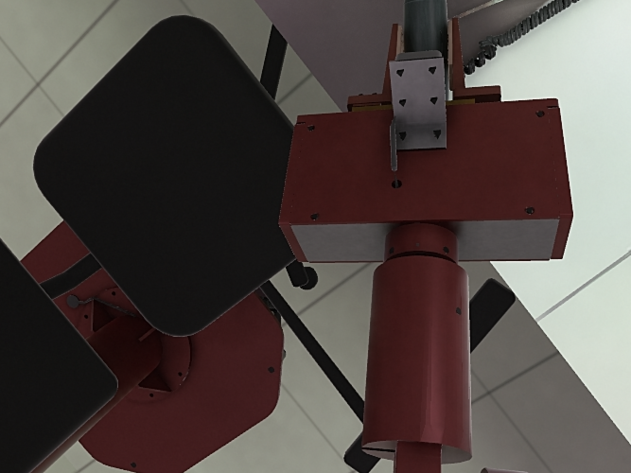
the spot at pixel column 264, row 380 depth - 47 inches
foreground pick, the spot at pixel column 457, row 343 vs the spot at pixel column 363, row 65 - the spot at pixel column 457, row 343
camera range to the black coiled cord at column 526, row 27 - 18 inches
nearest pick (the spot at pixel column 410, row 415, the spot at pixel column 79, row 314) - the spot at pixel column 410, row 415
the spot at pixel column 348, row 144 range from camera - 13 inches
